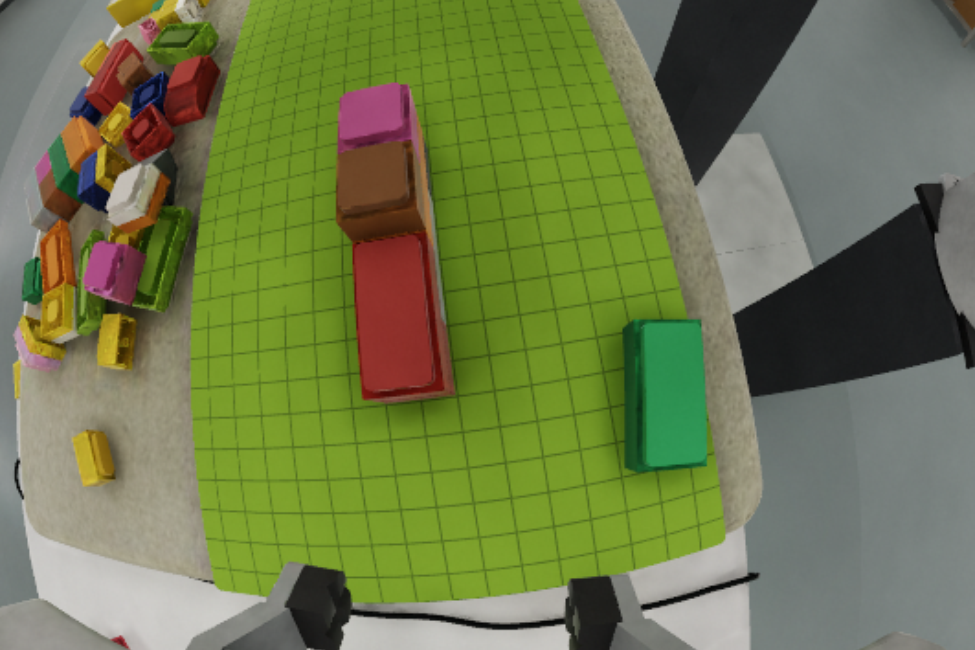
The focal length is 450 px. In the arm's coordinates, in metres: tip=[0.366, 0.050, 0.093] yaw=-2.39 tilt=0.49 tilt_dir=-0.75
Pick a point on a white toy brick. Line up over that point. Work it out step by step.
White toy brick: pixel (142, 208)
Spot straight below the gripper: (478, 521)
Error right in the image ≈ -0.190 m
Error up in the image ≈ 0.145 m
Image right, in the arm's axes = (cos(yaw), sin(yaw)) = (cos(-2.39), sin(-2.39)) = (-0.731, -0.683)
Image up, in the arm's axes = (-sin(yaw), cos(yaw)) = (0.683, -0.731)
Move = error right * image right + error up * image up = -0.190 * (-0.731, -0.683) + 0.145 * (0.683, -0.731) = (0.238, 0.024) m
Target = tip + move = (0.366, 0.050) + (0.238, 0.024) = (0.604, 0.074) m
Distance to move = sqrt(0.238^2 + 0.024^2) = 0.239 m
Already lined up (within 0.02 m)? 0.239 >= 0.02, so no
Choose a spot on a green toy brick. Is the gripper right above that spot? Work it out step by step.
Green toy brick: pixel (656, 397)
Spot straight below the gripper: (478, 521)
Error right in the image ≈ 0.072 m
Error up in the image ≈ 0.052 m
Image right, in the arm's axes = (cos(yaw), sin(yaw)) = (cos(-2.39), sin(-2.39)) = (-0.731, -0.683)
Image up, in the arm's axes = (-sin(yaw), cos(yaw)) = (0.683, -0.731)
Move = error right * image right + error up * image up = 0.072 * (-0.731, -0.683) + 0.052 * (0.683, -0.731) = (-0.017, -0.087) m
Target = tip + move = (0.366, 0.050) + (-0.017, -0.087) = (0.349, -0.037) m
Distance to move = sqrt((-0.017)^2 + (-0.087)^2) = 0.089 m
Lined up (within 0.02 m)? 0.089 >= 0.02, so no
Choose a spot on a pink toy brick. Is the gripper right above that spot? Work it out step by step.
Pink toy brick: pixel (125, 270)
Spot straight below the gripper: (478, 521)
Error right in the image ≈ -0.204 m
Error up in the image ≈ 0.111 m
Image right, in the arm's axes = (cos(yaw), sin(yaw)) = (cos(-2.39), sin(-2.39)) = (-0.731, -0.683)
Image up, in the arm's axes = (-sin(yaw), cos(yaw)) = (0.683, -0.731)
Move = error right * image right + error up * image up = -0.204 * (-0.731, -0.683) + 0.111 * (0.683, -0.731) = (0.225, 0.058) m
Target = tip + move = (0.366, 0.050) + (0.225, 0.058) = (0.591, 0.108) m
Distance to move = sqrt(0.225^2 + 0.058^2) = 0.232 m
Lined up (within 0.02 m)? 0.232 >= 0.02, so no
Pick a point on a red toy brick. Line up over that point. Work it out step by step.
Red toy brick: pixel (390, 276)
Spot straight below the gripper: (478, 521)
Error right in the image ≈ -0.032 m
Error up in the image ≈ 0.099 m
Image right, in the arm's axes = (cos(yaw), sin(yaw)) = (cos(-2.39), sin(-2.39)) = (-0.731, -0.683)
Image up, in the arm's axes = (-sin(yaw), cos(yaw)) = (0.683, -0.731)
Move = error right * image right + error up * image up = -0.032 * (-0.731, -0.683) + 0.099 * (0.683, -0.731) = (0.091, -0.051) m
Target = tip + move = (0.366, 0.050) + (0.091, -0.051) = (0.457, -0.001) m
Distance to move = sqrt(0.091^2 + (-0.051)^2) = 0.104 m
Already lined up (within 0.02 m)? 0.104 >= 0.02, so no
